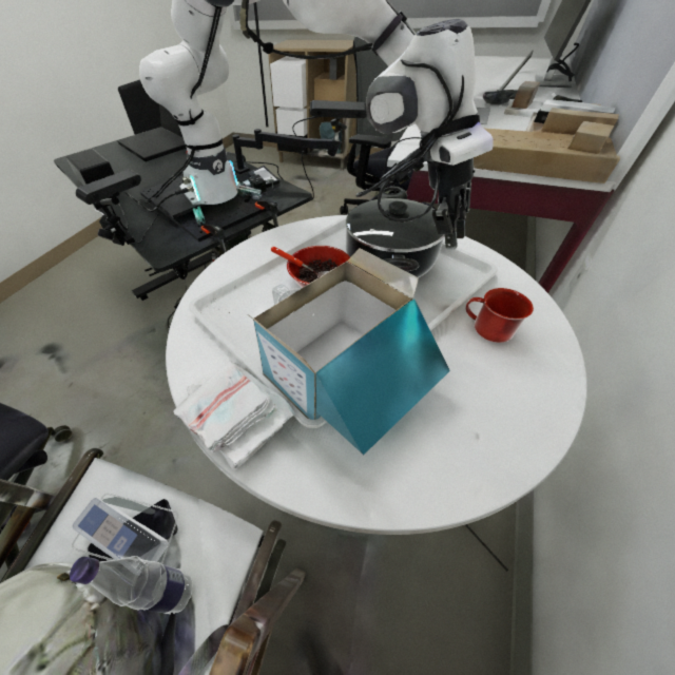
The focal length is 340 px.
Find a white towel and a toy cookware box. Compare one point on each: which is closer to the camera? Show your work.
White towel: pixel (264, 411), depth ≈ 58.5 cm
Toy cookware box: pixel (352, 375), depth ≈ 51.2 cm
Depths: 51.2 < 58.5
Answer: toy cookware box
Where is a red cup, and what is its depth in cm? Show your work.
Position in the image: (506, 309)
Opposite edges: (490, 290), (513, 335)
Apparent span = sqrt((513 - 490)^2 + (335 - 290)^2) = 51 px
Real span ≈ 10.5 cm
Distance = focal length * real span / apparent span = 340 * 10.5 / 51 = 70.0 cm
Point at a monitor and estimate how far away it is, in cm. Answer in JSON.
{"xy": [572, 8], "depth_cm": 160.2}
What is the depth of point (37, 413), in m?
1.54
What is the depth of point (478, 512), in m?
0.51
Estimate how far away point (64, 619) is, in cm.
45.7
